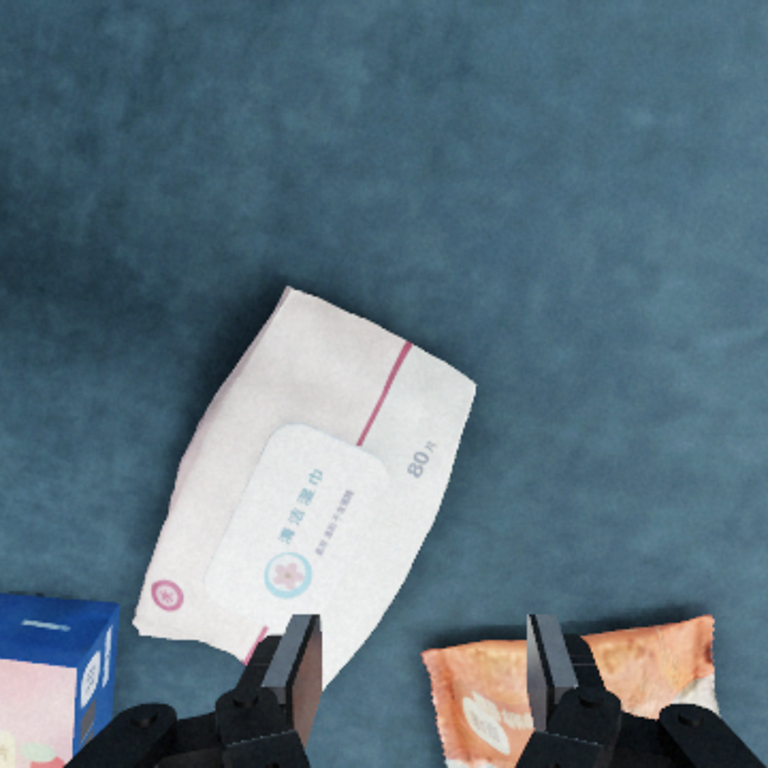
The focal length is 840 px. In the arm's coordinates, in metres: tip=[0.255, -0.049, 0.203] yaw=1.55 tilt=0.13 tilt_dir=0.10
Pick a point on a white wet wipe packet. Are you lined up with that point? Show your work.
White wet wipe packet: at (274, 470)
Going straight down, the gripper lands at: (427, 446)
Gap right in the image ≈ -0.063 m
Gap up in the image ≈ -0.007 m
Image right, in the arm's axes = (cos(yaw), sin(yaw)) = (cos(1.55), sin(1.55)) = (0.021, 1.000)
Image up, in the arm's axes = (-sin(yaw), cos(yaw)) = (-1.000, 0.021)
Move = gap right * image right + gap up * image up = -0.063 * (0.021, 1.000) + (-0.007) * (-1.000, 0.021) = (0.006, -0.063) m
Goal = tip + move = (0.255, -0.049) + (0.006, -0.063) = (0.261, -0.112) m
Distance to move = sqrt(0.006^2 + (-0.063)^2) = 0.063 m
Lined up (within 0.02 m)? 0.063 >= 0.02, so no
